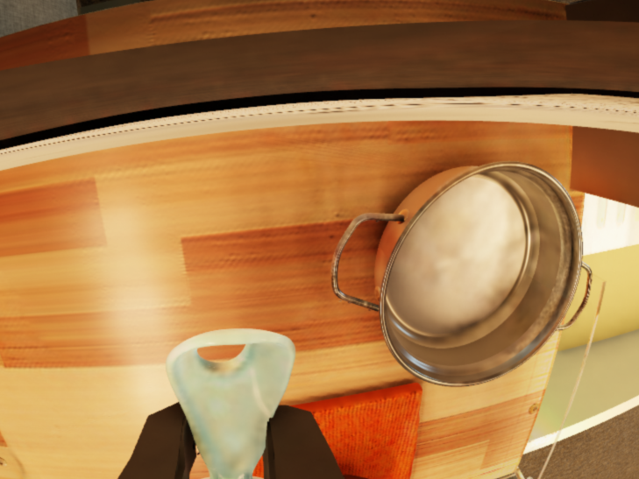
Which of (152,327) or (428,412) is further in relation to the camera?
(428,412)

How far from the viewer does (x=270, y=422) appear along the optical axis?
9.9 centimetres

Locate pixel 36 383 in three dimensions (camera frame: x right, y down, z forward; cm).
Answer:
(-13.7, 7.4, 17.0)

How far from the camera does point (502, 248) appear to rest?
190 mm

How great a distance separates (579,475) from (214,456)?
66.74 inches

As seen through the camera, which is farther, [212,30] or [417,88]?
[417,88]

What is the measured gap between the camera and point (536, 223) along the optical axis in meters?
0.185

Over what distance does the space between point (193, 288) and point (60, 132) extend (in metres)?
0.084

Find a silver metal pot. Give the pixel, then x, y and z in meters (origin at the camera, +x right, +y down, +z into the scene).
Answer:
[480, 303], at (0.079, 0.030, 0.197)

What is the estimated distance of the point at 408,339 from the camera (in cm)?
18.8

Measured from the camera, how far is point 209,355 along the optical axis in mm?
181

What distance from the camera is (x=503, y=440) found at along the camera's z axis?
0.240 meters

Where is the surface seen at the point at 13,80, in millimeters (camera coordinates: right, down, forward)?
(-14, -7, 15)

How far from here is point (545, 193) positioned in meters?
0.161

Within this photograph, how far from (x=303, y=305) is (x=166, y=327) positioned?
60mm

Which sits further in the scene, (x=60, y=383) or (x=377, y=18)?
(x=60, y=383)

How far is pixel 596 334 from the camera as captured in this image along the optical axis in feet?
1.203

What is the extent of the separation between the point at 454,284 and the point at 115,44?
0.174m
